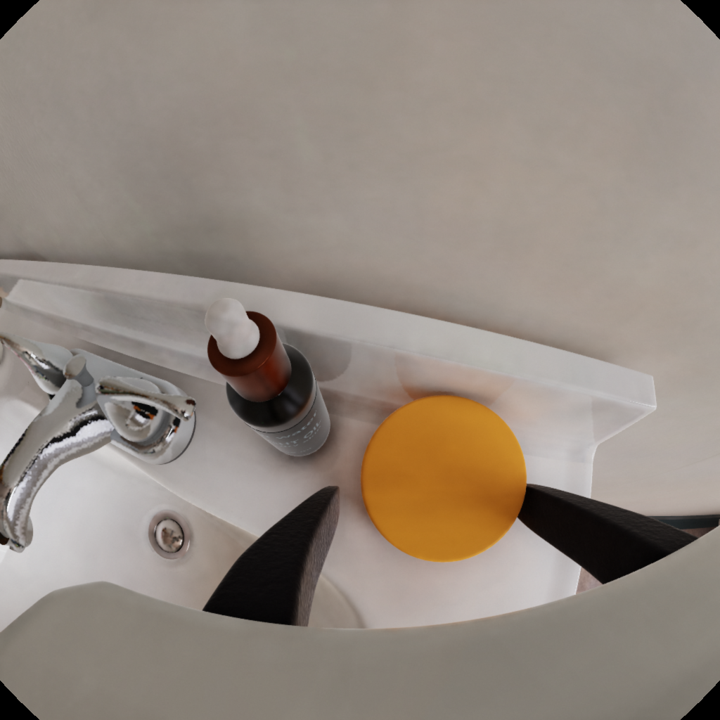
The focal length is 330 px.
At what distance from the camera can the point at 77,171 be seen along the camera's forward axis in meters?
0.10

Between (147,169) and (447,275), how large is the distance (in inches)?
5.25

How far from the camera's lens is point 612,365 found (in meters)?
0.12

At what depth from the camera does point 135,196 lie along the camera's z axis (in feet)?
0.39

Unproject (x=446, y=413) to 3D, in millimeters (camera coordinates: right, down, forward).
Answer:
(38, 23, 142)

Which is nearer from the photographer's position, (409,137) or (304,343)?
(409,137)

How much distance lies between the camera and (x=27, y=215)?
0.14 meters

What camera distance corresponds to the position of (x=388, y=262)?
0.420 feet

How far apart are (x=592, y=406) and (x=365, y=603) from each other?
0.15m

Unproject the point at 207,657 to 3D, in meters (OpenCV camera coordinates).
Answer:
(-0.023, 0.046, 0.033)

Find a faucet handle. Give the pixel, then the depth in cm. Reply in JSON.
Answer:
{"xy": [129, 399], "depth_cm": 11.2}

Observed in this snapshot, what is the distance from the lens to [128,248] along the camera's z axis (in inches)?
6.14

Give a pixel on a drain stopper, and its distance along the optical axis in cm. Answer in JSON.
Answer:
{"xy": [169, 533], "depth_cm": 26.1}

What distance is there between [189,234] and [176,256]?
26 millimetres

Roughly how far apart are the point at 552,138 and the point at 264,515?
200mm

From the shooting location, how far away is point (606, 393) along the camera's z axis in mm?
117

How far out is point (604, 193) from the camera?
0.235 ft

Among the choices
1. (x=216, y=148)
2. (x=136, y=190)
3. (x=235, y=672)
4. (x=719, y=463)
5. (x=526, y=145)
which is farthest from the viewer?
(x=719, y=463)

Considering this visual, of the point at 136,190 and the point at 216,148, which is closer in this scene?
the point at 216,148

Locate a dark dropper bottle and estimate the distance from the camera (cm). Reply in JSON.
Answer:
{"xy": [301, 403], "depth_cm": 11.7}
